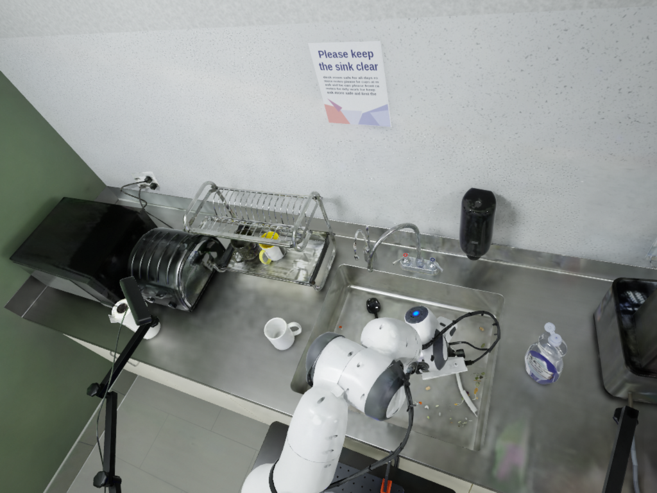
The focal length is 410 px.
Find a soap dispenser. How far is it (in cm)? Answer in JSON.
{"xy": [474, 222], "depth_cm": 123.4}
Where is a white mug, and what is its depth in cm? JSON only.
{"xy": [279, 326], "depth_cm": 151.8}
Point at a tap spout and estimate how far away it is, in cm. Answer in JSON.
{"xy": [419, 254], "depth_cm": 151.0}
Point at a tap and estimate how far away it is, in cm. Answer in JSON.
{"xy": [424, 269], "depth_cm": 154.3}
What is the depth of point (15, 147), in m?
1.758
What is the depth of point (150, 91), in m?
1.438
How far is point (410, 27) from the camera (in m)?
0.936
